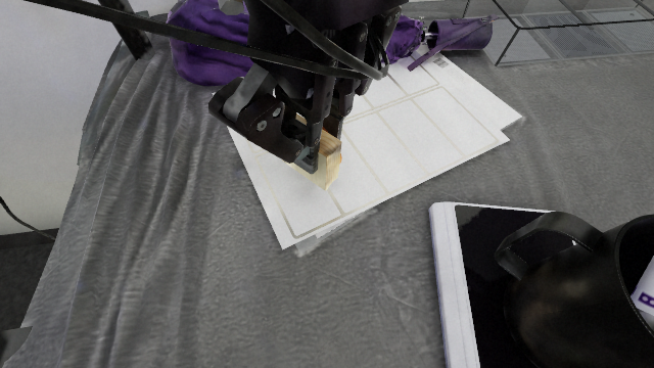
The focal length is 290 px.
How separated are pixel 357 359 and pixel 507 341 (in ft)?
0.362

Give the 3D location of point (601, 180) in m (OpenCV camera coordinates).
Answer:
(0.293, -0.004, 0.307)

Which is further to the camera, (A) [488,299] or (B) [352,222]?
(B) [352,222]

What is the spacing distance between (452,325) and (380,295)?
56 millimetres

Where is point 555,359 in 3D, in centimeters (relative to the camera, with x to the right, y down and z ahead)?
(13.8, 10.6, 17.3)

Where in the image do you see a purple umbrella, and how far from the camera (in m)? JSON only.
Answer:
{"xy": [399, 47], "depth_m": 0.371}

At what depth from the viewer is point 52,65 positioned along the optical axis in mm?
473

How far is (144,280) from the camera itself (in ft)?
0.780

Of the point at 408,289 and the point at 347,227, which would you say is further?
the point at 347,227

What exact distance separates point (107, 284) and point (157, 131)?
163mm

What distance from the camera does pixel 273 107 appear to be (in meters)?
0.126

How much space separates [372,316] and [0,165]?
87.8 cm

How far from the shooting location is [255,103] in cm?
12.6

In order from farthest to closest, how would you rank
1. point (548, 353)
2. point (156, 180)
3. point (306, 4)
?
point (156, 180)
point (548, 353)
point (306, 4)

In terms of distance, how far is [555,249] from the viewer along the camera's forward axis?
0.247m

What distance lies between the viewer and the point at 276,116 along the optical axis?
13.4 centimetres

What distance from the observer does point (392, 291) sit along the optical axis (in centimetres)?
24.2

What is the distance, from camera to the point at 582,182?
306mm
